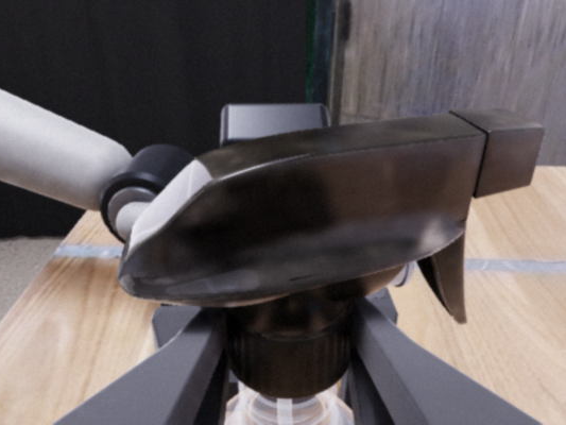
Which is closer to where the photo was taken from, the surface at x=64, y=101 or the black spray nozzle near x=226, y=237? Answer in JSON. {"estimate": "black spray nozzle near x=226, y=237"}
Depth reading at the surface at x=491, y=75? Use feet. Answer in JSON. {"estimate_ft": 5.7}
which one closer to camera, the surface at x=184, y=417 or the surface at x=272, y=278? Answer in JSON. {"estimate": "surface at x=184, y=417"}
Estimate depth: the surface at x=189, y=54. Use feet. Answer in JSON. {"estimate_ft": 5.4}
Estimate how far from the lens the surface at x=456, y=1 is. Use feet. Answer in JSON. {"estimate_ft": 5.3}
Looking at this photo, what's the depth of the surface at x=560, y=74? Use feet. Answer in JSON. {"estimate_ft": 5.7}
